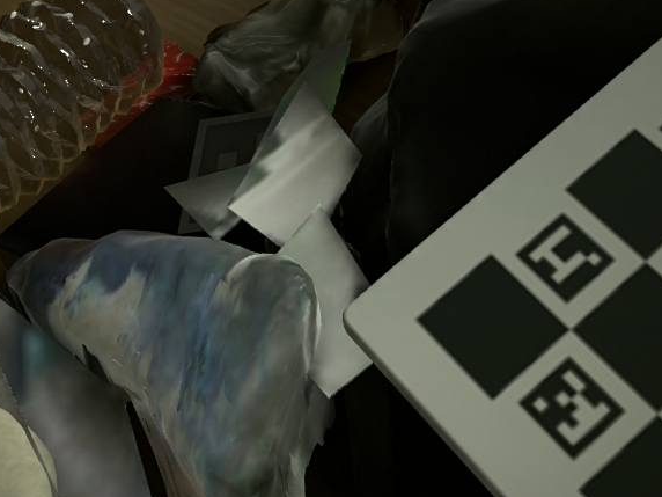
Can you see whether the plastic water bottle at pixel (19, 115) or the torn paper at pixel (289, 177) is farther from the camera?

The plastic water bottle

From the camera, how far is pixel (652, 472)?

196mm

Which has the larger distance to the camera, pixel (523, 95) or pixel (252, 365)?

Pixel (523, 95)

For this image, determine the depth of pixel (273, 177).

316mm

Which is the far one, pixel (615, 63) or pixel (164, 138)?

Pixel (164, 138)

